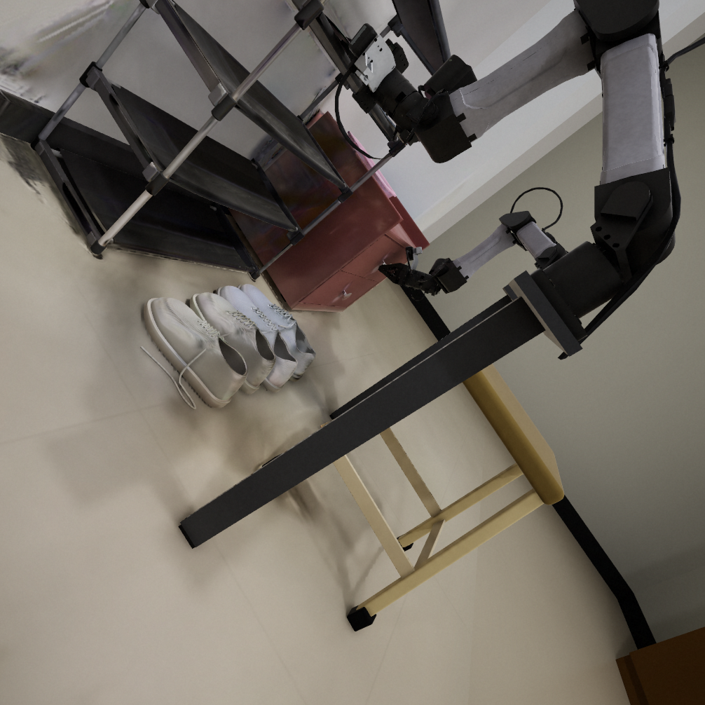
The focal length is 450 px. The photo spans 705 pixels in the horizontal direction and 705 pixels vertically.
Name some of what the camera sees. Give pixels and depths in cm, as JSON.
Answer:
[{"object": "maroon cabinet drawer", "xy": [344, 282], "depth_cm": 146.6}, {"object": "off-white shoe", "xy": [218, 384], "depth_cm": 82.2}, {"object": "brown stool", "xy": [498, 407], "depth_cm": 72.8}, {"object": "black shoe rack", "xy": [132, 209], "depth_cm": 78.4}]

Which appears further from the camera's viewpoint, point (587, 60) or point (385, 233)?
point (385, 233)

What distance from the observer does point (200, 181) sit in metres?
0.90

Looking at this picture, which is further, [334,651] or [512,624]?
[512,624]

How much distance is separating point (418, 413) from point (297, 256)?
0.91 m

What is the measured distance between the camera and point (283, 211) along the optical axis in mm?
1274

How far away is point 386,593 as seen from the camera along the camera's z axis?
2.594 feet

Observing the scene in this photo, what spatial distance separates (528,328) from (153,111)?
86.7 centimetres

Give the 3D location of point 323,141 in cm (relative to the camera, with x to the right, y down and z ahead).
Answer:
(-8.4, -61.4, 129.7)

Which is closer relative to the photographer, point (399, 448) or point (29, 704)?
point (29, 704)

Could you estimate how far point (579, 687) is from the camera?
1578mm

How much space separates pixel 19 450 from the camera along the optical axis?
523 mm

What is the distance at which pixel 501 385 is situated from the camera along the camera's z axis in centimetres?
86.6

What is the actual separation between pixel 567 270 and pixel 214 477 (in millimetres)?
613

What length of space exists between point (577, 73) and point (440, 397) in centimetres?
195.2

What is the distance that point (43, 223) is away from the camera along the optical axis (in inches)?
30.16

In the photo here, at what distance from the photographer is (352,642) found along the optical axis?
0.78m

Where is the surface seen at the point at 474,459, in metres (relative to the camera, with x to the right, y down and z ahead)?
(0.621, 0.543, 2.258)
